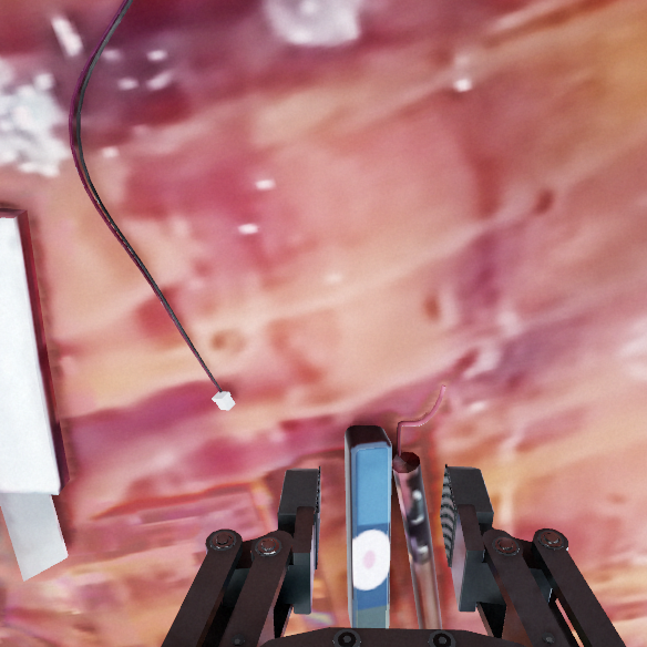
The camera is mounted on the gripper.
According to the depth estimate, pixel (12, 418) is 0.19 m from the camera.
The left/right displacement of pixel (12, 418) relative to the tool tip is 0.10 m to the left.
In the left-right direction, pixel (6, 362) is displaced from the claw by 0.10 m to the left.
